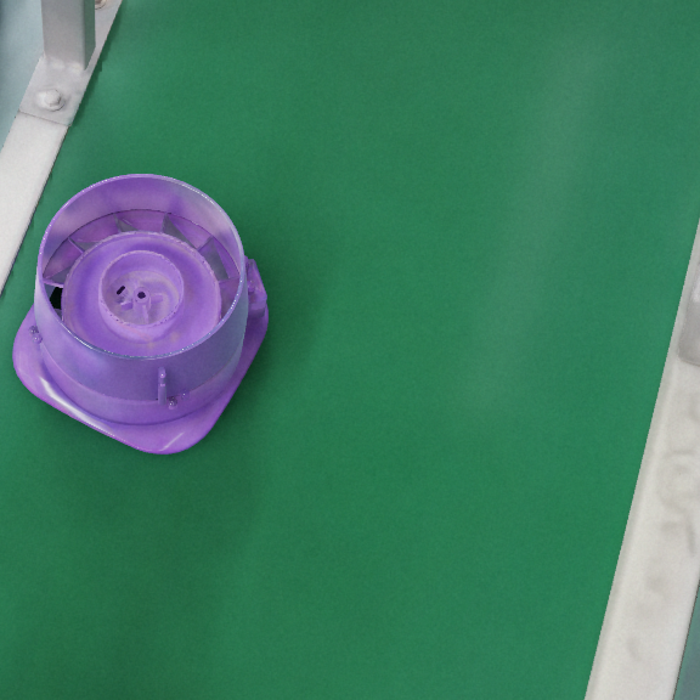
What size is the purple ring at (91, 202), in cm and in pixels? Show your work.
True size ≈ 13.2 cm
Edge pixels: (123, 398), (161, 176)
Apparent size = √((161 - 123)² + (398 - 176)²) = 225 px
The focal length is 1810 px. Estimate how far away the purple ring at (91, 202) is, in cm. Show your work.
Distance from the camera = focal length × true size / apparent size = 1810 × 13.2 / 225 = 106.2 cm
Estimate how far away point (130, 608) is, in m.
1.044
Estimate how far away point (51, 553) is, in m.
1.056
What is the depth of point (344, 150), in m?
1.169
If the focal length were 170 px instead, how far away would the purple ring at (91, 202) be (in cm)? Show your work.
Distance from the camera = focal length × true size / apparent size = 170 × 13.2 / 225 = 10.0 cm
